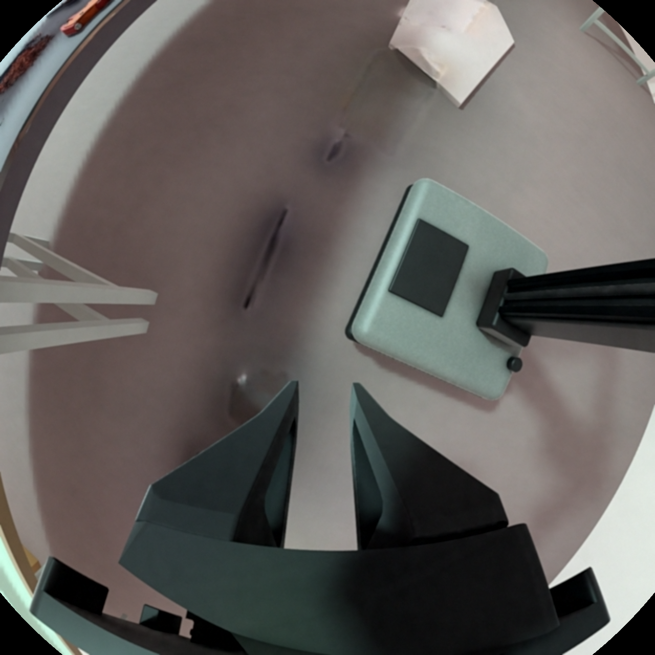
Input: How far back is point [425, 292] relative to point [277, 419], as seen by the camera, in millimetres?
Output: approx. 577 mm
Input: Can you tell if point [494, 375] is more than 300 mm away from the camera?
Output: yes
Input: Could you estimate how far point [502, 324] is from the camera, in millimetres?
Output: approx. 578 mm
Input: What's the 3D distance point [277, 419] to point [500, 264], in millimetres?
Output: approx. 767 mm
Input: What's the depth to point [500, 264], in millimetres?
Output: approx. 655 mm
